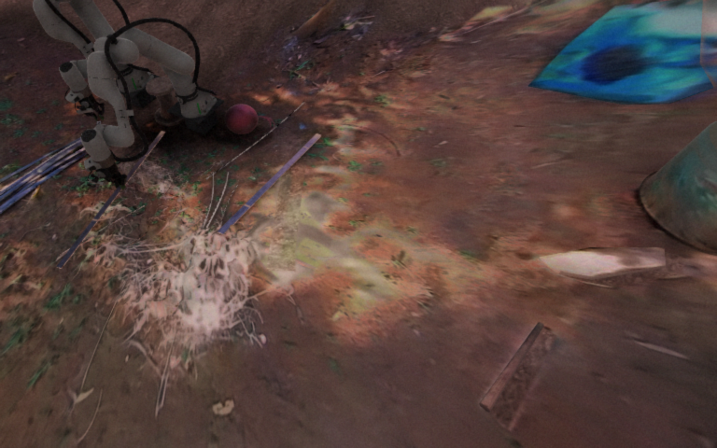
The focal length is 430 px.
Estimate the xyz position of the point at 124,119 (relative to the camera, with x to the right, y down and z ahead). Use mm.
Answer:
(-1092, -490, 2001)

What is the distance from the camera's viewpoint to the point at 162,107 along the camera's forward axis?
2.649 m

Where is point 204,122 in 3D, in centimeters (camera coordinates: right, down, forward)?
(-93.1, -61.4, 259.9)

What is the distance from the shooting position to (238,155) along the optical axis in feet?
8.209

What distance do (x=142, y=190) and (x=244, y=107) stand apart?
746 mm

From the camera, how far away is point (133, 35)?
1.997 metres

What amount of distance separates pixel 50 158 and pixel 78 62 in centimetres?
57.4

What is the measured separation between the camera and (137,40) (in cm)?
201.4

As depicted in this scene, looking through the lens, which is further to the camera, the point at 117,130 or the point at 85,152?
the point at 85,152

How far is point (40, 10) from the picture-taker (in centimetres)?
208.9

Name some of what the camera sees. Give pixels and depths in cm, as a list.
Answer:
- long flat strip (105, 204): 213.9 cm
- blue-purple bamboo strip (270, 181): 234.4 cm
- pink ball (247, 119): 253.9 cm

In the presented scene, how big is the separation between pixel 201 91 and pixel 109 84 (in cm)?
57.2

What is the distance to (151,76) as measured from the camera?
274.2 centimetres

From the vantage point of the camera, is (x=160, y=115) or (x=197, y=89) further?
(x=160, y=115)

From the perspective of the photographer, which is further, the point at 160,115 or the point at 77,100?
the point at 160,115

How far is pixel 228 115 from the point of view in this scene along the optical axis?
254.3 cm

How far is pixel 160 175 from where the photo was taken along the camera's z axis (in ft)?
7.819

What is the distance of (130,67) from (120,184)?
2.835ft
